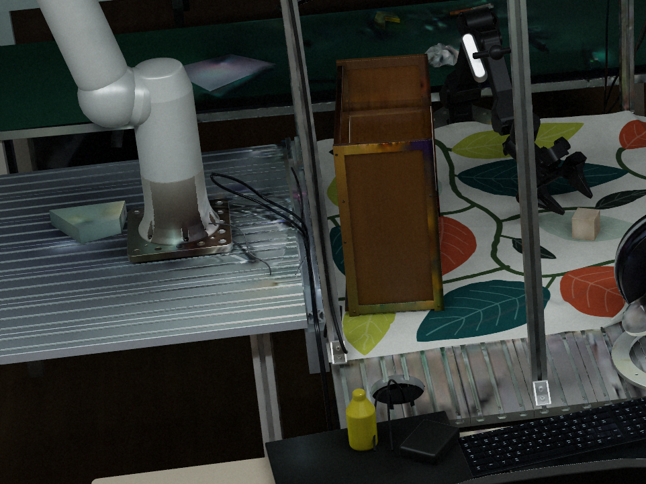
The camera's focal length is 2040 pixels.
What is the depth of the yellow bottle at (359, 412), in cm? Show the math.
Physical span ≈ 11.8 cm
Edge pixels: (358, 388), (363, 451)
Apparent span = √((363 - 358)² + (451 - 388)²) = 63 px
Depth = focal length × physical span / apparent span = 2040 × 11.8 / 63 = 382.1 cm
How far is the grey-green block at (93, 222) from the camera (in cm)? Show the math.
Physical span ≈ 15.1 cm
Edge pixels: (56, 227), (126, 219)
Apparent span = √((126 - 56)² + (227 - 219)²) = 70 px
Depth = focal length × physical span / apparent span = 2040 × 15.1 / 70 = 440.1 cm
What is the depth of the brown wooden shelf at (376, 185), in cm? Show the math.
Physical span ≈ 19.7 cm
Edge pixels: (337, 188), (437, 181)
Apparent span = √((437 - 337)² + (188 - 181)²) = 100 px
Depth = focal length × physical span / apparent span = 2040 × 19.7 / 100 = 401.9 cm
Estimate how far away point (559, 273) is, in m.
4.23
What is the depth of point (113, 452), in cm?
506.4
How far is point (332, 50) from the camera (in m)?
5.38
